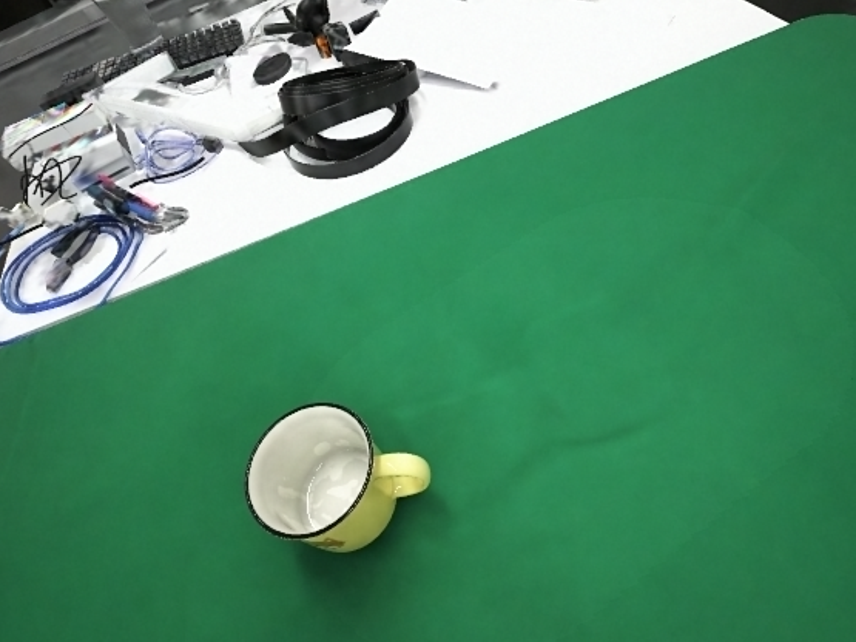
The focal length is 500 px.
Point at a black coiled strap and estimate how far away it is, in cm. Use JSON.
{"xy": [323, 111], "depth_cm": 66.8}
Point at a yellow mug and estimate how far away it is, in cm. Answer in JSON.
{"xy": [321, 466], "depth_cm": 42.9}
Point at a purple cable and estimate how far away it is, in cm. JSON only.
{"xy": [142, 164], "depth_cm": 84.4}
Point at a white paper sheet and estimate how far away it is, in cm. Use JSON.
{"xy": [449, 48], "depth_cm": 81.3}
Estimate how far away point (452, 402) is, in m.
0.445
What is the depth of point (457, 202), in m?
0.594
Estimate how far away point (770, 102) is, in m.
0.573
